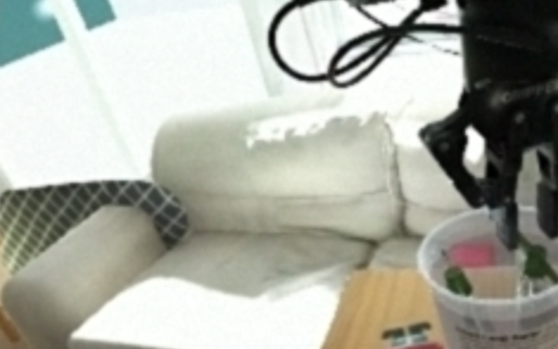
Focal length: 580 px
Prompt: I'm trying to figure out if the spot at column 518, row 262 or the spot at column 433, row 141 is closer to the camera. Which?
Response: spot at column 433, row 141

Prompt: How far does the spot at column 457, row 179 lie from the point of view of this shot? Measure in millimeters.
Response: 342

Prompt: Between the spot at column 506, row 169 and the spot at column 518, row 262, what's the distance? Measure in millimeters.
Response: 123

Prompt: How far does the spot at column 506, row 169 lie from the point of view of this shot? Measure in millimeters.
Response: 339

